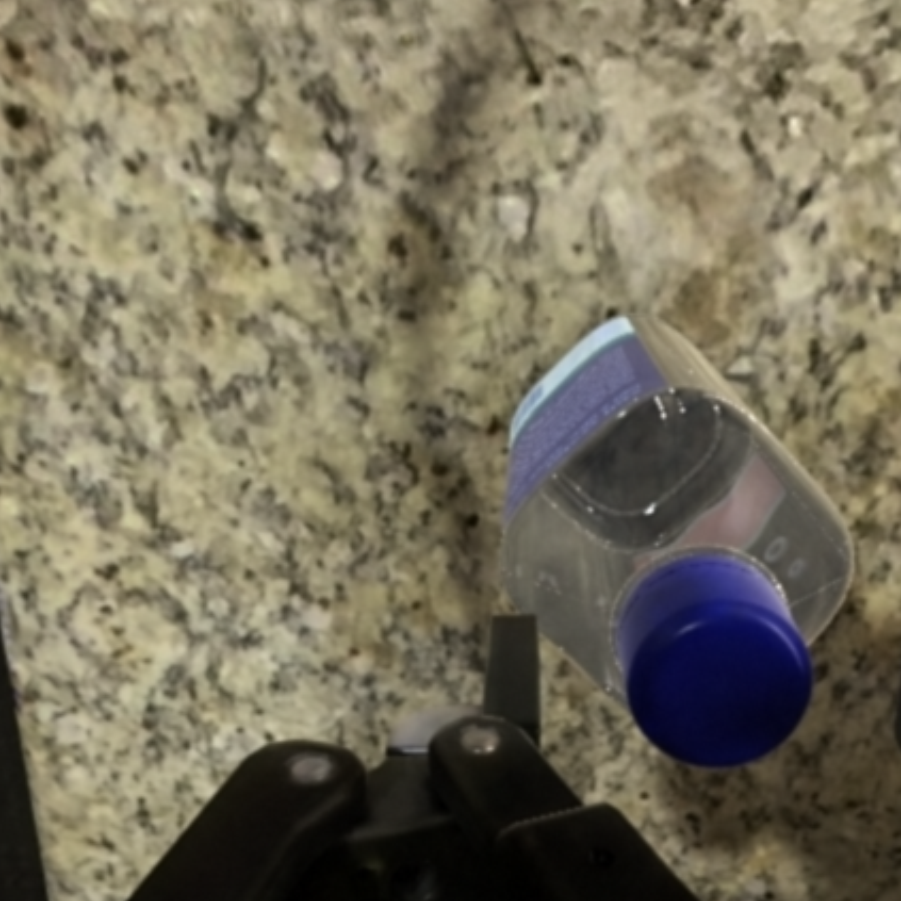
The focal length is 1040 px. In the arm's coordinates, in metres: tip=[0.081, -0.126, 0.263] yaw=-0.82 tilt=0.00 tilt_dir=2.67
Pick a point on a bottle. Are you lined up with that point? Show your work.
Bottle: pixel (580, 482)
Spot straight below the gripper: (627, 422)
Offset right in the image ≈ -0.020 m
Offset up in the image ≈ 0.018 m (measured in the arm's xy plane; from this camera angle, the point appears below the landing spot)
Image right, in the arm's axes = (cos(yaw), sin(yaw)) = (cos(-0.82), sin(-0.82)) = (0.682, -0.731)
Image up, in the arm's axes = (-sin(yaw), cos(yaw)) = (0.731, 0.682)
Move = offset right · image right + offset up · image up = -0.020 · (0.682, -0.731) + 0.018 · (0.731, 0.682) = (0.000, 0.027) m
Target = tip + move = (0.081, -0.126) + (0.000, 0.027) = (0.081, -0.099) m
Distance to move = √(0.000² + 0.027²) = 0.027 m
Lined up (within 0.02 m)? 0.027 ≥ 0.02, so no
